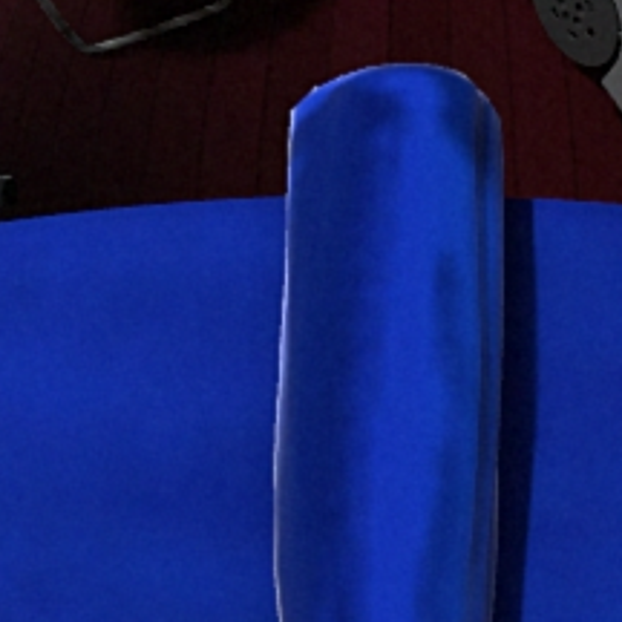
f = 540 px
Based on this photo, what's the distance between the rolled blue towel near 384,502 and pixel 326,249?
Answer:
approx. 51 mm
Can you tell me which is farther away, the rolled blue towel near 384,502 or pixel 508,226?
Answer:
pixel 508,226
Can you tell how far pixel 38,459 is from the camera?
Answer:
approx. 157 mm
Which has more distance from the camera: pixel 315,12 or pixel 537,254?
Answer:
pixel 315,12
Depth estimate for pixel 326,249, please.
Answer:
approx. 107 mm
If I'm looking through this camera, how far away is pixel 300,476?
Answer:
approx. 106 mm
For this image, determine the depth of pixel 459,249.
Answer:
approx. 100 mm
